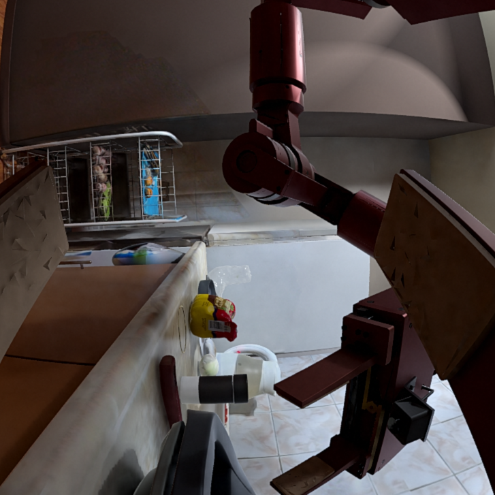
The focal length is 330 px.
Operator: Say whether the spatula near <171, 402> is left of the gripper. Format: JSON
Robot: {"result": true}
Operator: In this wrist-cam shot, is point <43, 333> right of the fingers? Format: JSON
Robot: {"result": false}
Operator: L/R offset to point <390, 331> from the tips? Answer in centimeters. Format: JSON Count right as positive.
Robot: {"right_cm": 10.1}
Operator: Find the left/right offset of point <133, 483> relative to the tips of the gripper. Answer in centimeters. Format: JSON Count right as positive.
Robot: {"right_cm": -7.6}
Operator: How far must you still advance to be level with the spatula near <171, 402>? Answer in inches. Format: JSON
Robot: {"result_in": 5.4}
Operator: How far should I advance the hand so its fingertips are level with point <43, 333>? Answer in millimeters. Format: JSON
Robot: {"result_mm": 204}
